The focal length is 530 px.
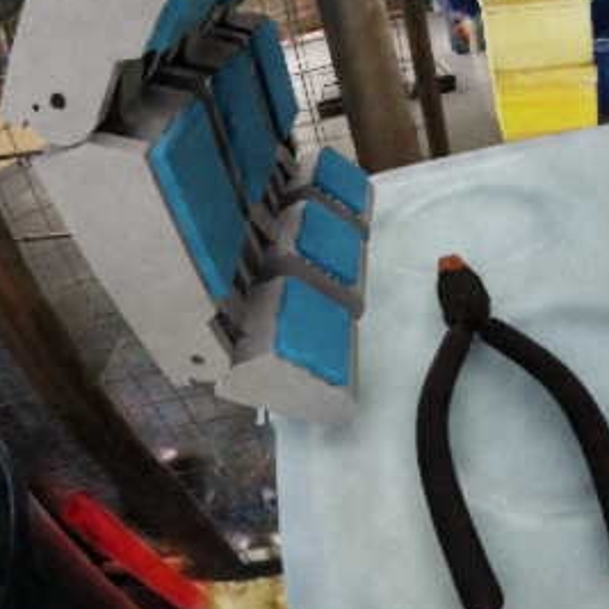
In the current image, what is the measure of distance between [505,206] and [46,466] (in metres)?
1.09

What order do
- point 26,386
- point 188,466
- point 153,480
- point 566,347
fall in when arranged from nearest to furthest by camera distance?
point 566,347 → point 26,386 → point 153,480 → point 188,466

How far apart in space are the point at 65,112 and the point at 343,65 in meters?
0.51

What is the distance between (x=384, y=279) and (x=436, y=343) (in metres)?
0.04

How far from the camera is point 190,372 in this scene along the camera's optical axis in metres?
0.11

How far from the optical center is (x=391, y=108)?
0.55m

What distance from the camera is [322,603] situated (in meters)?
0.10

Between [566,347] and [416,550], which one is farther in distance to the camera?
[566,347]

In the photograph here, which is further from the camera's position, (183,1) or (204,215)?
(204,215)

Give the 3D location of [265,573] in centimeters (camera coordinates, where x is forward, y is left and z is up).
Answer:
(117.7, 12.6, -64.2)

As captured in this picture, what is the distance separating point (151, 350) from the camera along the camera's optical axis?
0.11 meters

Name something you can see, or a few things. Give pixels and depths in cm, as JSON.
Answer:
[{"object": "small pliers", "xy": [480, 589], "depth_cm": 8.2}, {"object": "red pipe", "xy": [108, 530], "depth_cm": 89.3}]

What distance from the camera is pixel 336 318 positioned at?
0.12m

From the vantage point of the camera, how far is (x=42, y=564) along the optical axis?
0.59m

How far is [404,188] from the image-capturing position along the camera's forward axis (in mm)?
245

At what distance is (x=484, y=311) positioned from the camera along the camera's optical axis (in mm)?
145

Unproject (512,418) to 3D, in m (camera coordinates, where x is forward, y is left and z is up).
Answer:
(0.124, -0.051, -0.030)

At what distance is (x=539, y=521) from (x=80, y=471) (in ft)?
3.58
